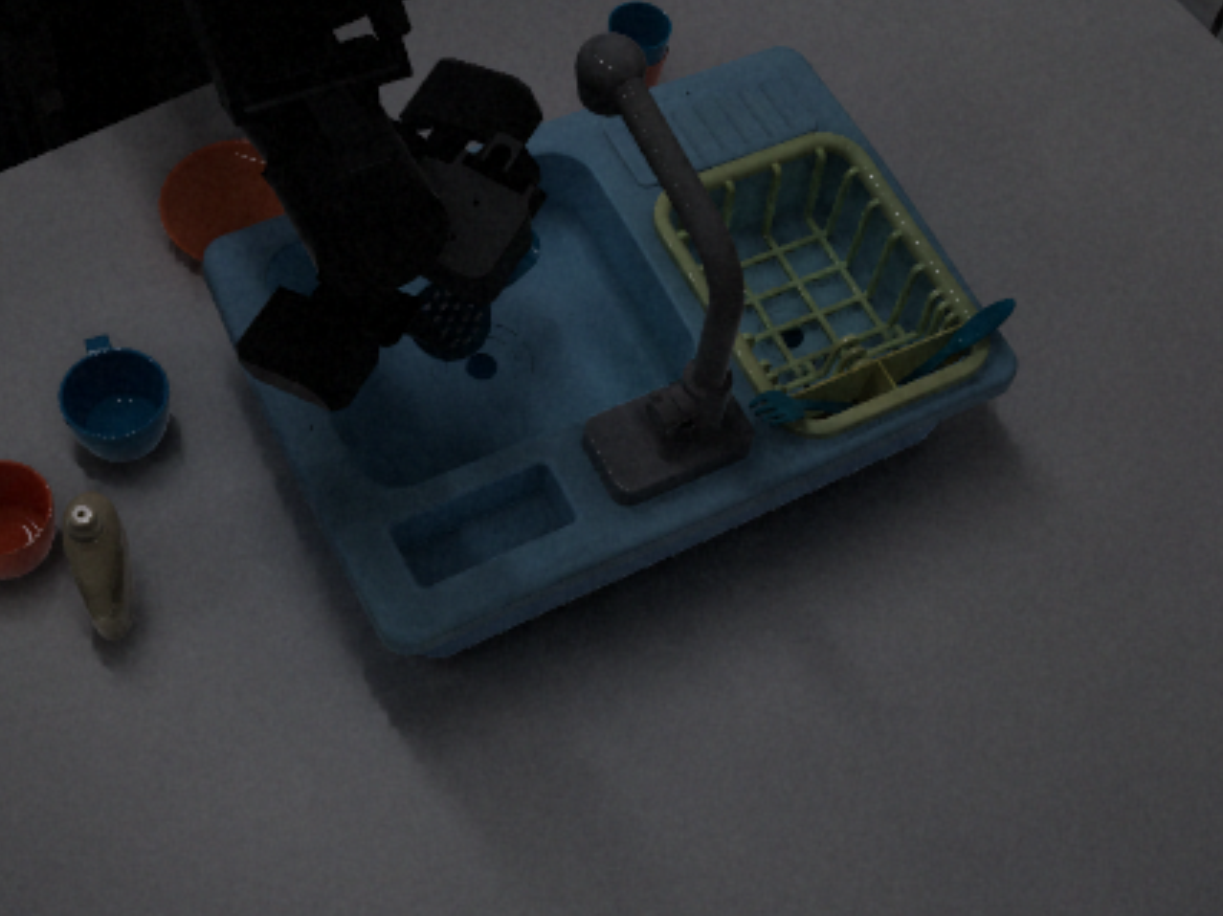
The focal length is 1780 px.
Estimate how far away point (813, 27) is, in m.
1.25
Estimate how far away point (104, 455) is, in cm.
98.6
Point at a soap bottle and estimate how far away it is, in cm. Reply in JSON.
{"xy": [116, 587], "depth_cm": 91.6}
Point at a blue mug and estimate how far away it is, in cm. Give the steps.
Position in the image: (133, 400)
Edge pixels: (65, 376), (165, 426)
Size in the image = √((165 − 65)² + (426 − 376)²) = 112 px
True size ≈ 6.1 cm
Depth = focal length × true size / size in the image = 1780 × 6.1 / 112 = 96.9 cm
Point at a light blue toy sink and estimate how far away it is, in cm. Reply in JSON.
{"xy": [541, 489], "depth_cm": 95.1}
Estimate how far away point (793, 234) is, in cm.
110.1
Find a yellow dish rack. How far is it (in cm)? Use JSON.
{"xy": [879, 380], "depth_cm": 98.9}
